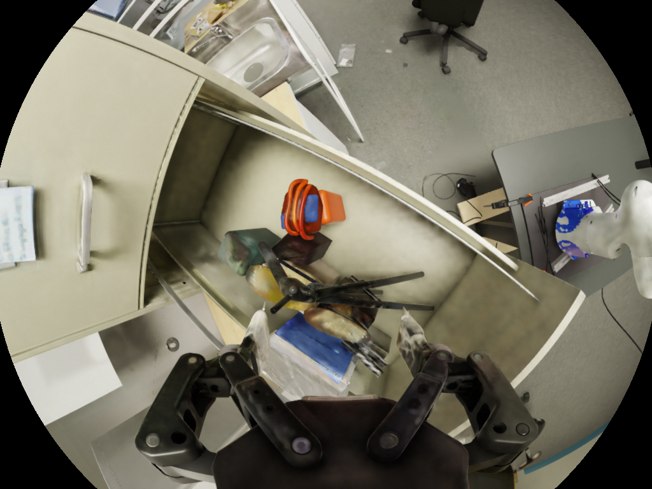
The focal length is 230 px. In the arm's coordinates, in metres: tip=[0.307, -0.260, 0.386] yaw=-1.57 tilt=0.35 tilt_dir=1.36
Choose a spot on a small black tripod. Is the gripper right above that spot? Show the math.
Small black tripod: pixel (320, 291)
Where the gripper would land: (381, 247)
Gap right in the image ≈ -0.050 m
Gap up in the image ≈ -0.029 m
Image right, in the arm's axes = (cos(yaw), sin(yaw)) = (cos(-1.57), sin(-1.57)) = (0.001, -1.000)
Image up, in the arm's axes = (-sin(yaw), cos(yaw)) = (1.000, 0.001)
Move = gap right * image right + gap up * image up = -0.050 * (0.001, -1.000) + (-0.029) * (1.000, 0.001) = (-0.029, 0.050) m
Goal = tip + move = (0.307, -0.260) + (-0.029, 0.050) = (0.278, -0.210) m
Distance to move = sqrt((-0.029)^2 + 0.050^2) = 0.058 m
Lined up (within 0.02 m)? 0.058 >= 0.02, so no
